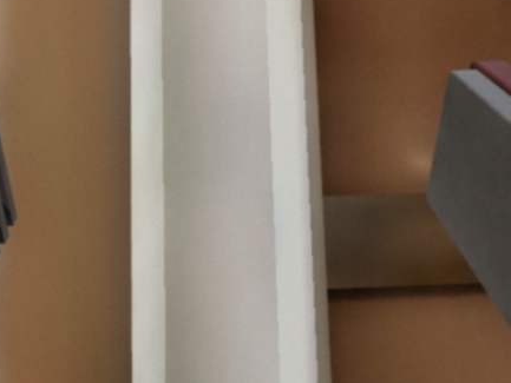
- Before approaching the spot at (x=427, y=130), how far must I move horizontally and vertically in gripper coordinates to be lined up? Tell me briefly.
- It's 4.5 cm right and 1.8 cm down.
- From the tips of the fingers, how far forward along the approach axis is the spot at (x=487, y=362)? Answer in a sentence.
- The approach-axis offset between the TCP and the spot at (x=487, y=362) is 1.5 cm.
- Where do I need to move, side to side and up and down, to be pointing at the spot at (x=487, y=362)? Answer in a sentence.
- The sideways and vertical offset from the gripper's axis to the spot at (x=487, y=362) is 5.3 cm right and 5.5 cm down.
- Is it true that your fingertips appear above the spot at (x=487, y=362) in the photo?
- Yes.
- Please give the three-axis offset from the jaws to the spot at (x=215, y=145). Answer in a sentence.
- In the end effector's own frame, reaching the spot at (x=215, y=145) takes a move of 0.0 cm left, 0.3 cm down and 0.6 cm forward.
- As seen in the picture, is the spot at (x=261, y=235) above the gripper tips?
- No.
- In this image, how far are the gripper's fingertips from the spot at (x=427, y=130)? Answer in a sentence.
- The Euclidean distance from the gripper fingertips to the spot at (x=427, y=130) is 6.5 cm.
